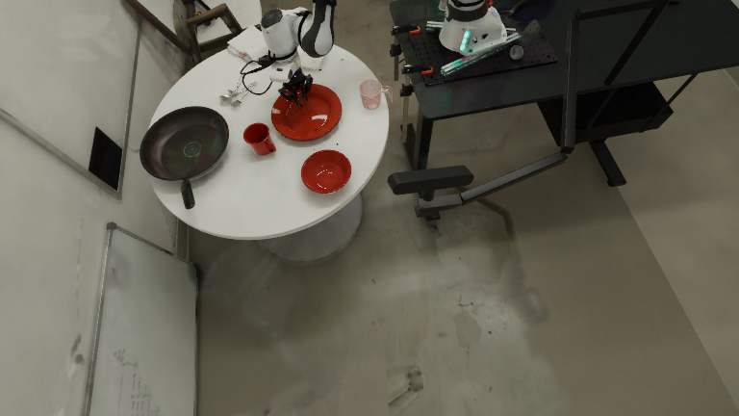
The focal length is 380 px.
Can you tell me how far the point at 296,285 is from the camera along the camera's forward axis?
1.898 m

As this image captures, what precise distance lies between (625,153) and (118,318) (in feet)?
8.289

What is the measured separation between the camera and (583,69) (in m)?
1.278

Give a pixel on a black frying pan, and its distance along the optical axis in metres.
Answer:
[183,150], 1.387 metres

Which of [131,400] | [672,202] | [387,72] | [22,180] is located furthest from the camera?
[387,72]

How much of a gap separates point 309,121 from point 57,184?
84.6 centimetres

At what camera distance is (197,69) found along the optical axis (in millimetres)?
1566

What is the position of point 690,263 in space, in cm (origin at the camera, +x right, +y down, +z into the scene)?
(153.2, 26.4, 181.9)

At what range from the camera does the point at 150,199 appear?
177.7 centimetres

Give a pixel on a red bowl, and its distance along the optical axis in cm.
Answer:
(336,175), 129.6 cm

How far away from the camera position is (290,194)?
50.46 inches

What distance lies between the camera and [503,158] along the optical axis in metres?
2.137

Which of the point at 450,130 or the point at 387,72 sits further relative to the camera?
the point at 387,72

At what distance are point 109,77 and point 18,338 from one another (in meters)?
1.104

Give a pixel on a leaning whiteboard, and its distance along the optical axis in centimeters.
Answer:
(135, 354), 141.3 centimeters

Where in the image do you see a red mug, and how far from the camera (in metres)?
(262, 137), 1.382 metres

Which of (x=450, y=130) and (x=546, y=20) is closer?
(x=546, y=20)

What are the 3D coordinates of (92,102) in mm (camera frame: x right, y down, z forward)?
(-1077, -410, 1484)

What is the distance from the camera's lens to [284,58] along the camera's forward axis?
1.188 m

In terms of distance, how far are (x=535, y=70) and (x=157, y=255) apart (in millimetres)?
1681

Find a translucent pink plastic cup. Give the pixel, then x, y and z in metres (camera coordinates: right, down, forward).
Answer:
(375, 89), at (0.023, -0.437, 1.401)

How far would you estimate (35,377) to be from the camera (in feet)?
3.397
